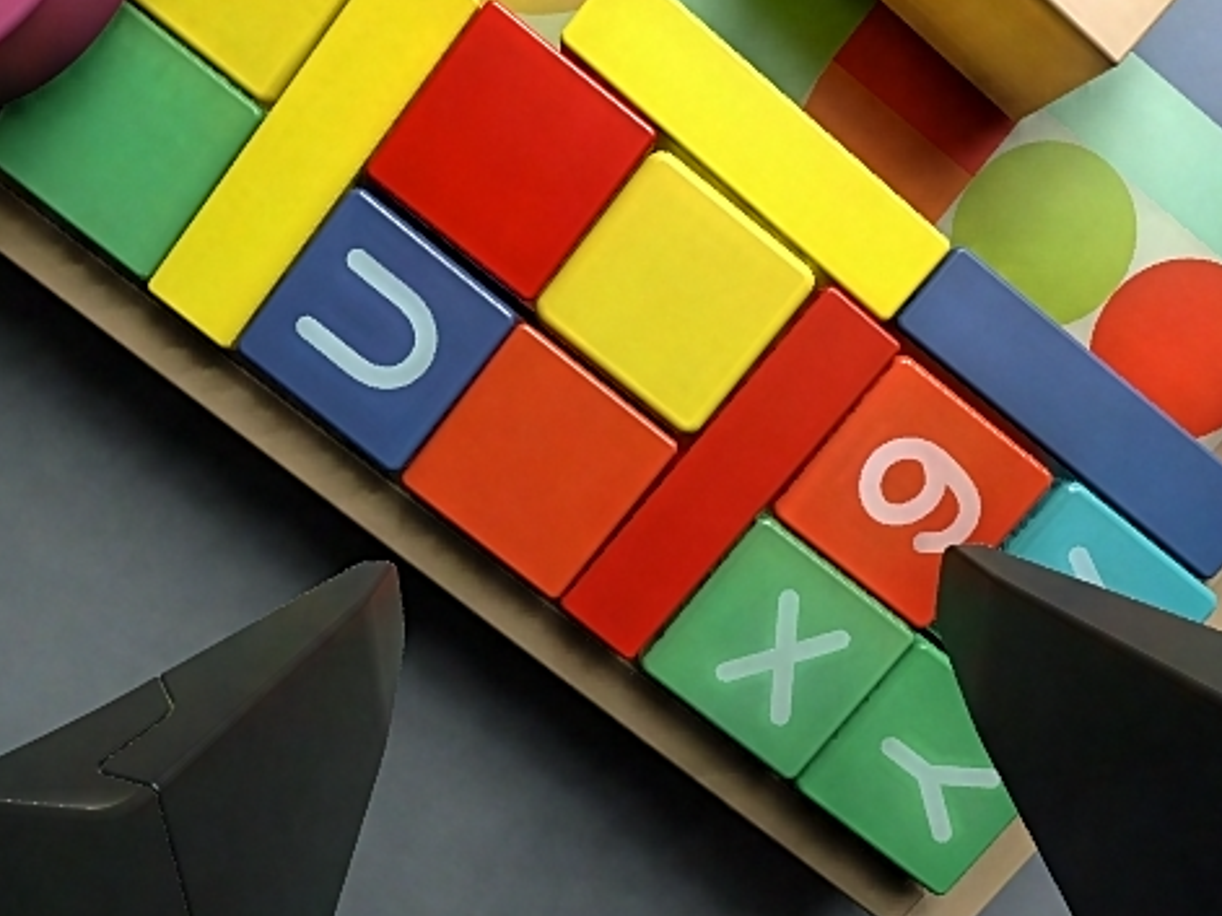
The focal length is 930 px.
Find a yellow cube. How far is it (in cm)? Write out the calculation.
Location: (623, 291)
Endpoints: (607, 377), (740, 210)
Apparent size = sqrt((740 - 607)**2 + (377 - 210)**2) = 213 px
Actual size ~ 2.9 cm
Distance from the camera = focal length * actual size / apparent size = 930 * 2.9 / 213 = 12.7 cm
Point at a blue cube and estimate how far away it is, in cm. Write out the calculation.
Location: (387, 307)
Endpoints: (313, 412), (441, 252)
Apparent size = sqrt((441 - 313)**2 + (412 - 252)**2) = 205 px
Actual size ~ 2.9 cm
Distance from the camera = focal length * actual size / apparent size = 930 * 2.9 / 205 = 13.2 cm
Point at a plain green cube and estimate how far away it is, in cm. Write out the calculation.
Location: (149, 102)
Endpoints: (54, 78), (207, 198)
Apparent size = sqrt((207 - 54)**2 + (198 - 78)**2) = 194 px
Actual size ~ 2.5 cm
Distance from the camera = focal length * actual size / apparent size = 930 * 2.5 / 194 = 12.0 cm
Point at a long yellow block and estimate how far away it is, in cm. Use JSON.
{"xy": [271, 185], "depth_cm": 12.7}
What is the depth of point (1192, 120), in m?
0.151
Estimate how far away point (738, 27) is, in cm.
15.0
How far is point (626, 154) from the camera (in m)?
0.125
